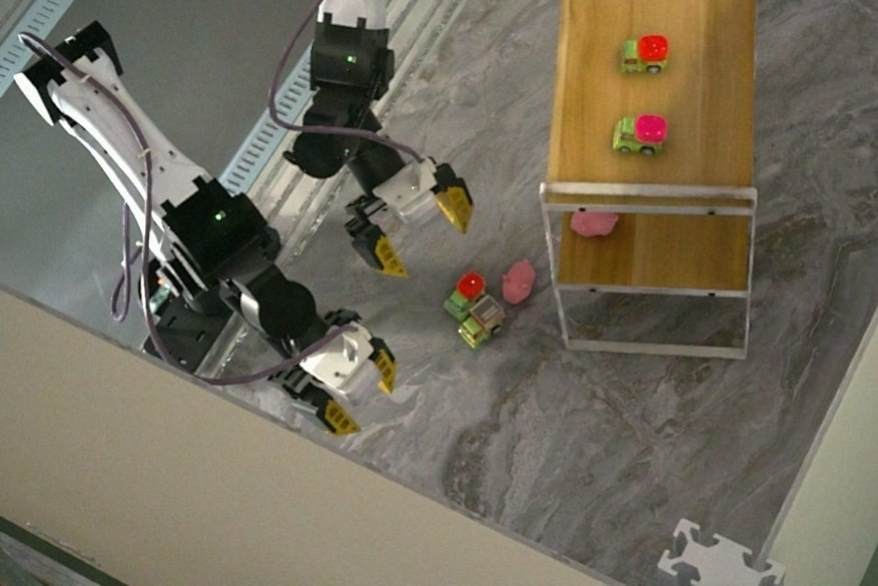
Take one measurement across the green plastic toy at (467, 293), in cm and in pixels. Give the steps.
Actual span: about 5.5 cm
Opposite edges: (450, 312), (482, 278)
Apparent span = sqrt((482 - 450)^2 + (312 - 278)^2) = 47 px
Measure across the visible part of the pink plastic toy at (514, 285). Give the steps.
Actual span: about 4.6 cm
Opposite edges: (503, 296), (533, 269)
Apparent span = sqrt((533 - 503)^2 + (296 - 269)^2) = 40 px
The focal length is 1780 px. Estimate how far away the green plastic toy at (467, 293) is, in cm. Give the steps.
Depth = focal length * actual span / apparent span = 1780 * 5.5 / 47 = 208.3 cm
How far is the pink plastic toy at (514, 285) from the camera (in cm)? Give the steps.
Depth = focal length * actual span / apparent span = 1780 * 4.6 / 40 = 204.7 cm
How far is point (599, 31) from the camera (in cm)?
180.8
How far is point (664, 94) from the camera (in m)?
1.764
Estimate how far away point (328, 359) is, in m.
1.708
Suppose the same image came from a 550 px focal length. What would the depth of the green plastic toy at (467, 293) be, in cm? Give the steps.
Depth = focal length * actual span / apparent span = 550 * 5.5 / 47 = 64.4 cm
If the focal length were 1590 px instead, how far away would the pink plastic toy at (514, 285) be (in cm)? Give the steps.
Depth = focal length * actual span / apparent span = 1590 * 4.6 / 40 = 182.8 cm
